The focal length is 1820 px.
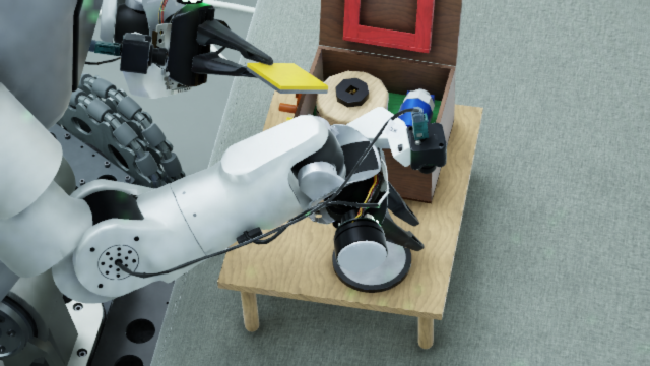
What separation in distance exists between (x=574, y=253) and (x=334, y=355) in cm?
25.8

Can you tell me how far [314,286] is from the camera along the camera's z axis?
1.637 metres

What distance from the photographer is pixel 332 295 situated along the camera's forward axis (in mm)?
1630

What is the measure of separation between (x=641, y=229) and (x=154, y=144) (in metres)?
0.618

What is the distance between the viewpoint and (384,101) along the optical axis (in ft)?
5.570

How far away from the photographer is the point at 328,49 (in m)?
1.717

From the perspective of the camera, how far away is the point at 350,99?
1691 mm

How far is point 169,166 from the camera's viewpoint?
2.134m

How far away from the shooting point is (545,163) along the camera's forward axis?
5.992ft

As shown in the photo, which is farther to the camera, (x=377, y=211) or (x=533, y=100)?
(x=533, y=100)

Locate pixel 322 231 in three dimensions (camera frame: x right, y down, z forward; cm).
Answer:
(-0.2, 4.4, 167.7)

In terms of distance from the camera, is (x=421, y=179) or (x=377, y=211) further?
(x=421, y=179)

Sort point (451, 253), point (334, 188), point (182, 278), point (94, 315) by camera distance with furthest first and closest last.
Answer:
point (94, 315) → point (182, 278) → point (451, 253) → point (334, 188)

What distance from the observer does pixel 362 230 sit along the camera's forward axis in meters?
1.511

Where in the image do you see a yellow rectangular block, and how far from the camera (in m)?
(301, 80), 1.623 m

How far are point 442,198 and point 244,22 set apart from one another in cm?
85.2

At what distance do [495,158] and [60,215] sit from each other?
20.85 inches

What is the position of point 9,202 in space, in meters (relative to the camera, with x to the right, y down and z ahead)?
(-0.248, 0.016, 1.429)
